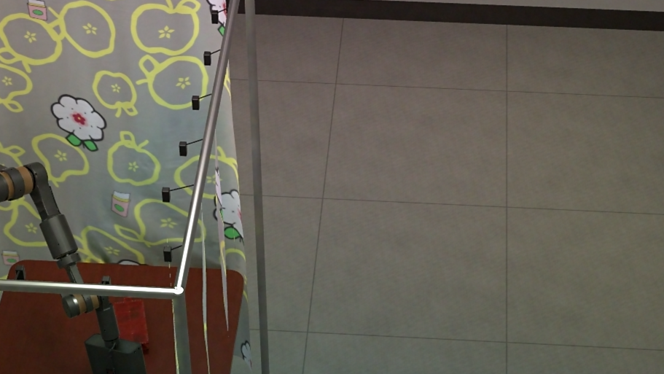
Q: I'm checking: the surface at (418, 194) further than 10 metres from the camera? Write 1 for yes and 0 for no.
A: 0
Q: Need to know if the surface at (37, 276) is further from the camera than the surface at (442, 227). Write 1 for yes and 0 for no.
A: 0
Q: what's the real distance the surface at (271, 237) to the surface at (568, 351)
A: 1.03 metres
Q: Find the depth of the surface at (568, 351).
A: 5.31 metres
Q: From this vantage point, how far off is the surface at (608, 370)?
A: 5.25 metres
